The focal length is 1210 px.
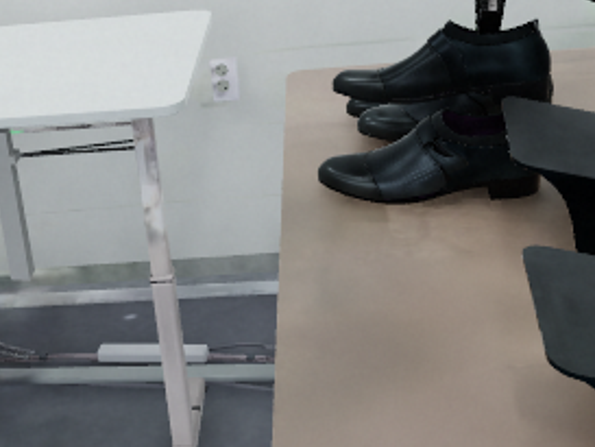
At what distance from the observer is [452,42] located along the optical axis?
152.1 centimetres

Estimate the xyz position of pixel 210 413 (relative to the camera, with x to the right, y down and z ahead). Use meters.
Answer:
(-0.196, 0.421, 2.722)

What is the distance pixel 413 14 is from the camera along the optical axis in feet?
9.899

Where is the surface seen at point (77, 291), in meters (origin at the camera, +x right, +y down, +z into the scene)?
(-0.603, 0.186, 3.289)

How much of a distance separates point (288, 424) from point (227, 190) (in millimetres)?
2141

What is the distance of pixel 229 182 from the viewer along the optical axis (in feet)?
10.517

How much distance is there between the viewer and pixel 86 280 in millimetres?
3322

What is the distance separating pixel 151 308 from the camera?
10.413 feet

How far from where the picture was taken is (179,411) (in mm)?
2527

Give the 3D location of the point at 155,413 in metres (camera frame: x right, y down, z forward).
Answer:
(-0.320, 0.425, 2.735)

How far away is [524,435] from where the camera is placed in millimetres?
1065

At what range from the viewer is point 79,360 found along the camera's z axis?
9.676 ft

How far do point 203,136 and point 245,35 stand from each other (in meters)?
0.294

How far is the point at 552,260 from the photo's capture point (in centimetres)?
109.5
